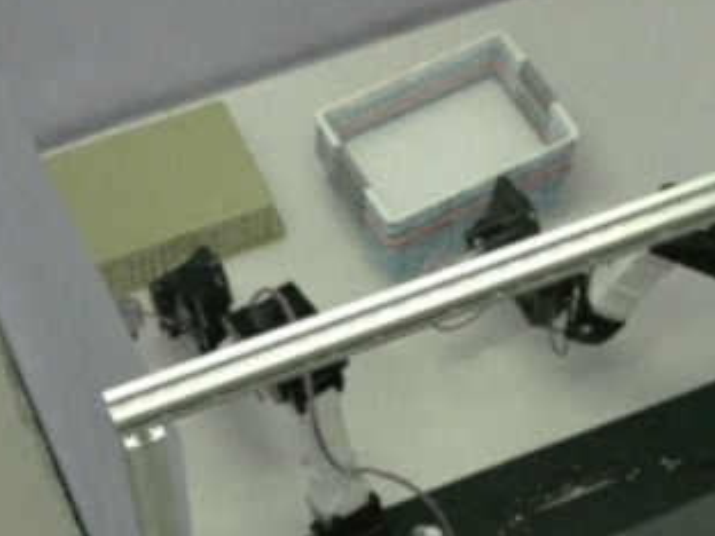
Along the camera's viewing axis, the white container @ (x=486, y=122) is 3.01 meters out.
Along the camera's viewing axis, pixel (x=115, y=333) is 1.88 meters out.
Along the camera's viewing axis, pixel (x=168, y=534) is 1.81 meters out.
